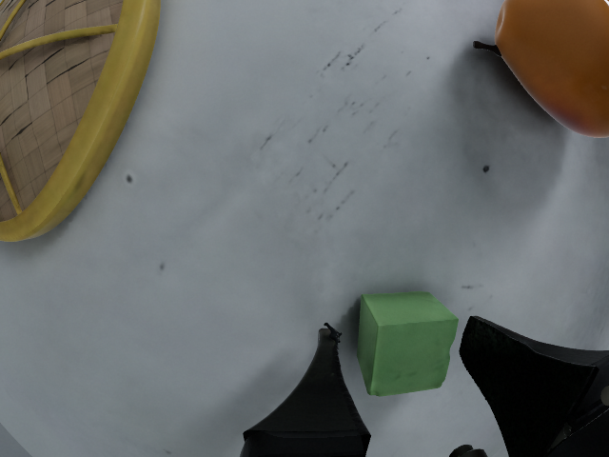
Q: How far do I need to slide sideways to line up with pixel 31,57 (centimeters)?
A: Should be 19.0 cm left.
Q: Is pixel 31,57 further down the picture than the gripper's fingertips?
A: No.
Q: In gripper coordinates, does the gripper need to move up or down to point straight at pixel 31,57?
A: The gripper should go up.
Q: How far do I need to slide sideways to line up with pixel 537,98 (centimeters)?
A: Should be 7.5 cm right.
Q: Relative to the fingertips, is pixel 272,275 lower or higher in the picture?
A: Pixel 272,275 is higher in the picture.
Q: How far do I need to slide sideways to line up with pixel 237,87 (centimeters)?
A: Should be 7.3 cm left.
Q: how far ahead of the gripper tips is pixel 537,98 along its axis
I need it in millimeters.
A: About 14 mm, forward only.
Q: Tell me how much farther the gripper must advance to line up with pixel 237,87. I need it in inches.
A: Something like 1.2 in.
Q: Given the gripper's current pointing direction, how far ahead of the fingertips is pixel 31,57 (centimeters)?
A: Estimated 0.6 cm.
